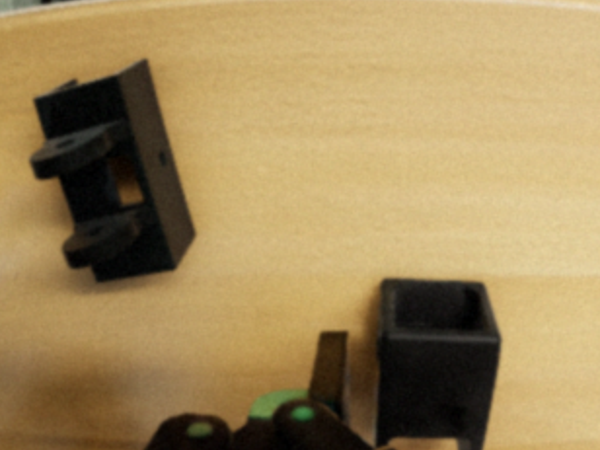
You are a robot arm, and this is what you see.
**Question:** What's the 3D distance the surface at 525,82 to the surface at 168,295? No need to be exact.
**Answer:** Approx. 17cm.

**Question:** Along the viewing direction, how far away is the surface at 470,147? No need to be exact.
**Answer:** Approx. 25cm.

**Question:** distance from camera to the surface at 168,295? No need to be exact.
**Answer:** Approx. 29cm.

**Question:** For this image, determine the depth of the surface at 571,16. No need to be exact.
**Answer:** Approx. 22cm.

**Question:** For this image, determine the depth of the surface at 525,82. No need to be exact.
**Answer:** Approx. 23cm.

